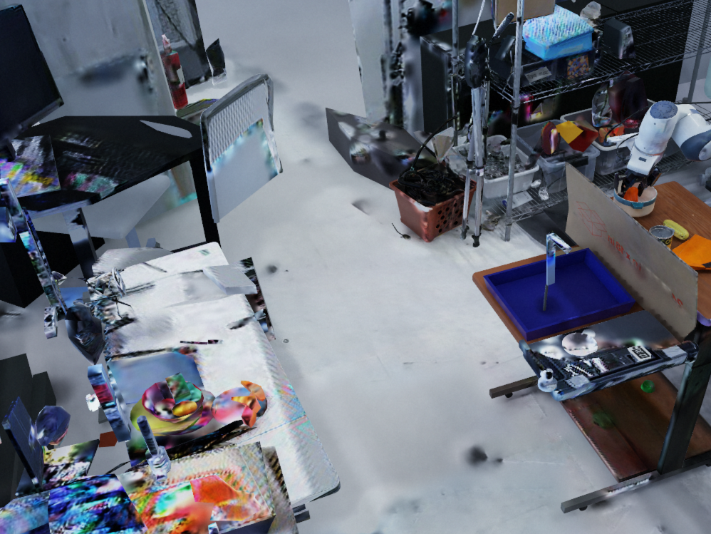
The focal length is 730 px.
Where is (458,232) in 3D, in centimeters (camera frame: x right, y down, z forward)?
(50.0, -17.0, 355.3)

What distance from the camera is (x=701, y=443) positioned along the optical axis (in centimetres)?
239.8

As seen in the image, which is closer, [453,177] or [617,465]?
[617,465]

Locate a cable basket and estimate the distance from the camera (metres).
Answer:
(434,206), 3.349 metres

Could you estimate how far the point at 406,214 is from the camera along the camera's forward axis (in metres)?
3.572

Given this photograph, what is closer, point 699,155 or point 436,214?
point 699,155

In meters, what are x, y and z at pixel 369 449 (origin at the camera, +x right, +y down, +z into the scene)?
(0.049, 0.645, 2.590)

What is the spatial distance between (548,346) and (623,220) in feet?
1.359

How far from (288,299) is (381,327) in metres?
0.471

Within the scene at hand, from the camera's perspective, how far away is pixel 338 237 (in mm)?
3615

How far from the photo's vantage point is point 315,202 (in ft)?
12.762

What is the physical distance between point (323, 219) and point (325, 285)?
53.1 centimetres

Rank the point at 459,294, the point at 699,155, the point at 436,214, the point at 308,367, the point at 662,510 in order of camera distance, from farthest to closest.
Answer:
1. the point at 436,214
2. the point at 459,294
3. the point at 308,367
4. the point at 662,510
5. the point at 699,155

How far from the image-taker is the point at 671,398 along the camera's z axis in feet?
8.383

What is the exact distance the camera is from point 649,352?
6.286 feet

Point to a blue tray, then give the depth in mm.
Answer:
(580, 274), 2238 mm

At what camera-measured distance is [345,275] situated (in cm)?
337.5

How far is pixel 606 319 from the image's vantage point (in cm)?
207.9

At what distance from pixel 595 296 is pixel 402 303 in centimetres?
114.9
